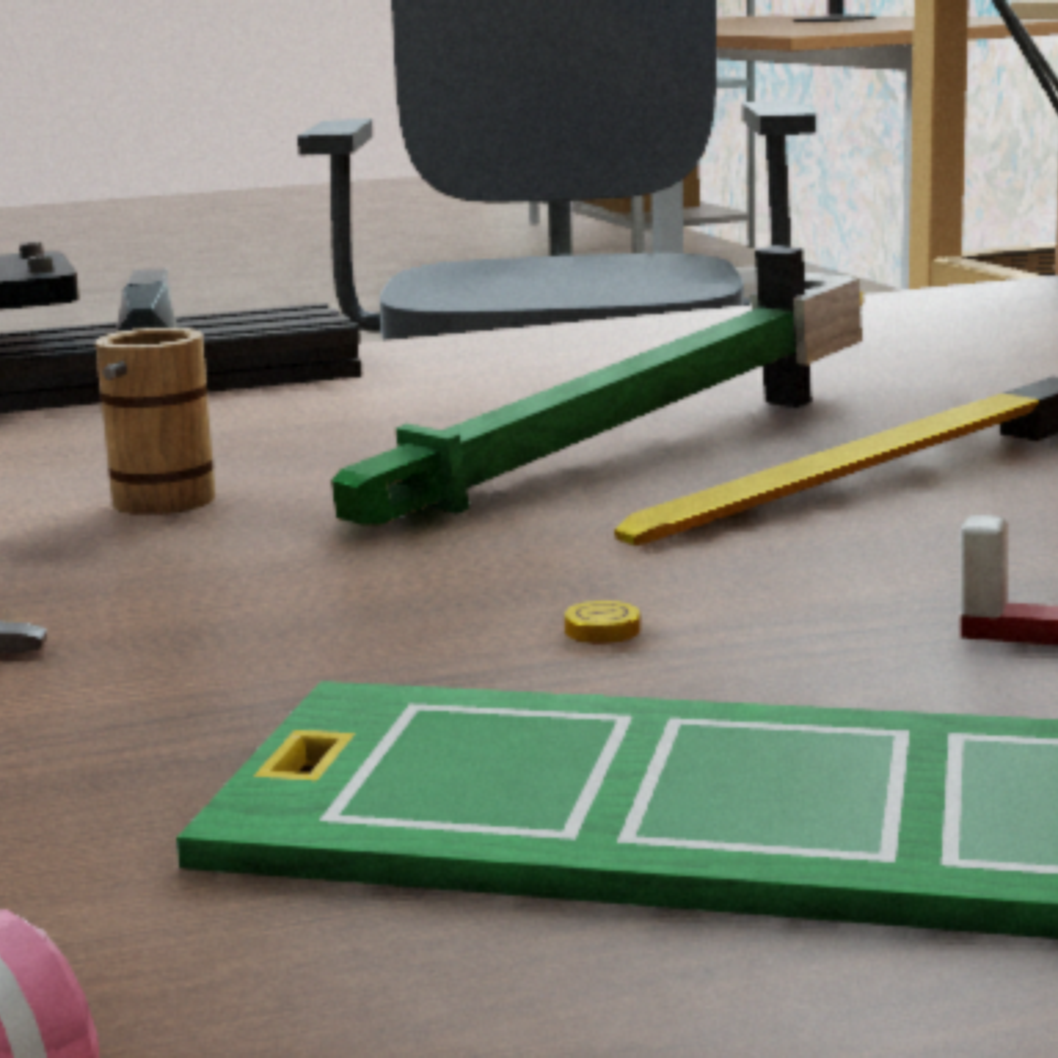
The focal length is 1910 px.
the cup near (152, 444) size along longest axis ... 5.6 cm
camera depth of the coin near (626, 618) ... 42.0 cm
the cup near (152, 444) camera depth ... 53.3 cm
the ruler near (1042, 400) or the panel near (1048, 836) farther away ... the ruler
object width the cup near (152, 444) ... 2.9 cm
